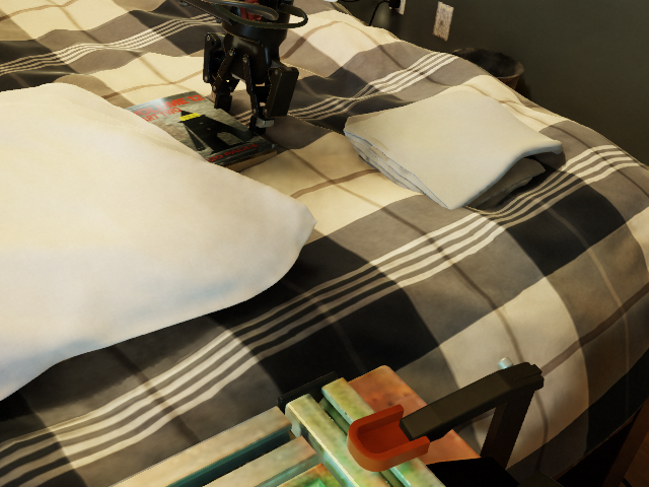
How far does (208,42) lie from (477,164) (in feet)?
1.131

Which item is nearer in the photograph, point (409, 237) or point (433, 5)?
point (409, 237)

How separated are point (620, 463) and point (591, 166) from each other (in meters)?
0.541

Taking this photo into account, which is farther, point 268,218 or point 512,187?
point 512,187

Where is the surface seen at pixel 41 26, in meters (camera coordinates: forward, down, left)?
(1.088, -0.319, 0.418)

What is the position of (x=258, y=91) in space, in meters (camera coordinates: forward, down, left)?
(0.830, -0.171, 0.075)

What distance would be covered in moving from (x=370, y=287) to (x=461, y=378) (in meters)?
0.111

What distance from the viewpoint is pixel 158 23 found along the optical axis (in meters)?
1.119

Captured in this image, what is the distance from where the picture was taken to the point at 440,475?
15.81 inches

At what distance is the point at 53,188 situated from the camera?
622 mm

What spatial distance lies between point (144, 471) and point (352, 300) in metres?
0.307

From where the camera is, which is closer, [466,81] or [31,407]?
[31,407]

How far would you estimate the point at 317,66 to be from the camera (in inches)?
41.46

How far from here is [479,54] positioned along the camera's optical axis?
2.323m

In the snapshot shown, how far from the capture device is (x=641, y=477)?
4.333 feet

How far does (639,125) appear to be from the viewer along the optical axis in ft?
6.833

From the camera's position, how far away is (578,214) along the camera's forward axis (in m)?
0.777
